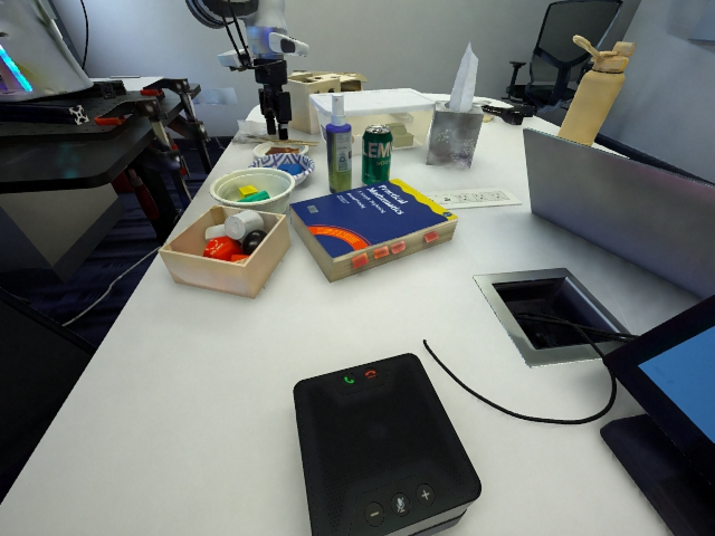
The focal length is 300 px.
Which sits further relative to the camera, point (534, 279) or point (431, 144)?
point (431, 144)

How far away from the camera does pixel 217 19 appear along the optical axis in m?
0.597

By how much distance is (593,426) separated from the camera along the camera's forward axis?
0.304 m

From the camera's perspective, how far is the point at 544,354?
0.363 meters

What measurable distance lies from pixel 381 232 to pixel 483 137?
710 mm

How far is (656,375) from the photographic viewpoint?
10.50 inches

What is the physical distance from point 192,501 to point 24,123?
2.182 feet

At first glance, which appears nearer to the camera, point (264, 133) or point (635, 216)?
point (635, 216)

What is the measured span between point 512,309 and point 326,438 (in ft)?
1.224

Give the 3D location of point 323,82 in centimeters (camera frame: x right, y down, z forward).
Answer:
(-10.3, -56.1, 90.8)

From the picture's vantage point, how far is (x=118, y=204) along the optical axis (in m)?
1.953

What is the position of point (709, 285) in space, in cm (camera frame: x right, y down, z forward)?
(47.5, 2.3, 40.5)

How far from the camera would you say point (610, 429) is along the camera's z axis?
285 millimetres

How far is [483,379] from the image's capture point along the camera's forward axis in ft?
1.117

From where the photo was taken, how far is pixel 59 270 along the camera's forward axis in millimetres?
1475

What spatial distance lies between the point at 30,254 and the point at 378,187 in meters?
1.735

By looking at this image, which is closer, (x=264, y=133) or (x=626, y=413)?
(x=626, y=413)
